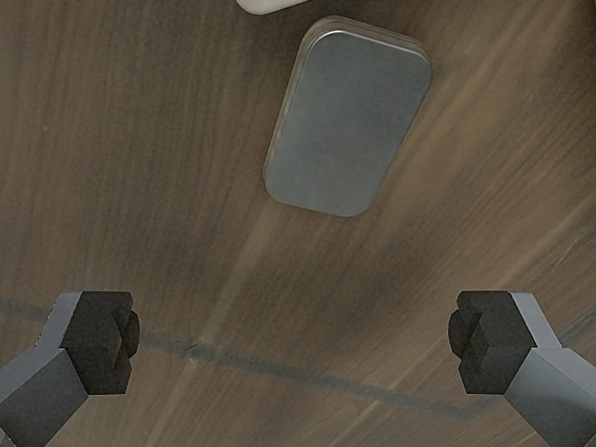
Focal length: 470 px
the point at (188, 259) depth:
0.32 m
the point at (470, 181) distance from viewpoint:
0.28 m
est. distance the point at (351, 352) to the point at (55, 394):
0.32 m
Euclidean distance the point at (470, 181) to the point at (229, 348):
0.22 m
